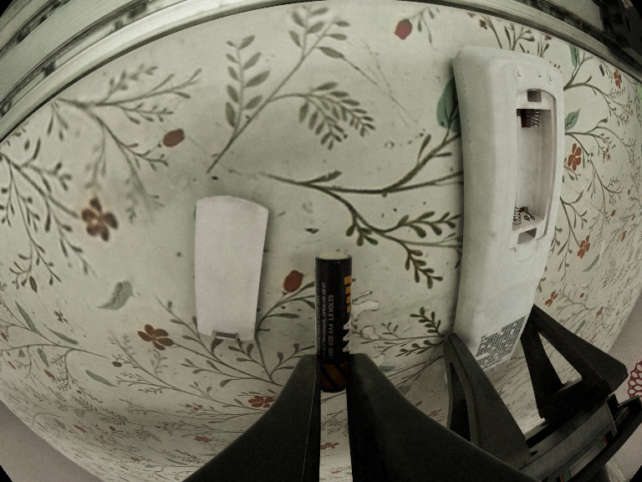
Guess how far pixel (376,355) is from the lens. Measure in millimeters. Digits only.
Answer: 133
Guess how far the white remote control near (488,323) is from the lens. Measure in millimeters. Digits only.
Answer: 109
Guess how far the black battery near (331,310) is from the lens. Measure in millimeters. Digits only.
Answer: 70
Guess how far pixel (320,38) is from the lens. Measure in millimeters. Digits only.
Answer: 70
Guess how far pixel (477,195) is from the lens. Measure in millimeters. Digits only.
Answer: 87
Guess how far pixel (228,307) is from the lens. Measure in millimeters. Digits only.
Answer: 101
